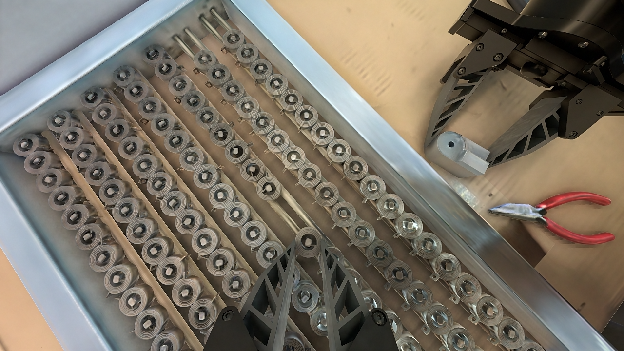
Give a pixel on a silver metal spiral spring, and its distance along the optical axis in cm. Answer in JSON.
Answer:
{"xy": [311, 297], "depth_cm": 15.3}

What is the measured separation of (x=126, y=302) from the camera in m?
0.14

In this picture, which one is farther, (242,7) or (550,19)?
(242,7)

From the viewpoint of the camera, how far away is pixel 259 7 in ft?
0.57

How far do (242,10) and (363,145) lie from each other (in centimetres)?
17.0

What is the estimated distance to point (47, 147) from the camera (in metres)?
0.17

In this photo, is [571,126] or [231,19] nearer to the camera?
[571,126]

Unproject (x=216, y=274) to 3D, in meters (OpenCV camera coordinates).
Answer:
(-0.077, 0.079, 0.148)

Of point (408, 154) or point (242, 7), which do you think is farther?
point (242, 7)

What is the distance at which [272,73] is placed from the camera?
180 mm

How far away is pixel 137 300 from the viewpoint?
5.72 inches

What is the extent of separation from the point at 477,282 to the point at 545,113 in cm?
14.5

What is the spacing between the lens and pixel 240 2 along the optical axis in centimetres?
17.4

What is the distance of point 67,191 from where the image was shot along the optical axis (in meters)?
0.16

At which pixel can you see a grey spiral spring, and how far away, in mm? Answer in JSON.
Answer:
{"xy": [303, 237], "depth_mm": 144}

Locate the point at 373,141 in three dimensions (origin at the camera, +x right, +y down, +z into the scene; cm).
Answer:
(5.2, -2.9, 15.4)

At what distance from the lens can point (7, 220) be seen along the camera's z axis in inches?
5.62

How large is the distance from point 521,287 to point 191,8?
14.71 inches

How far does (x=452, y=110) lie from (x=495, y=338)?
0.19 metres
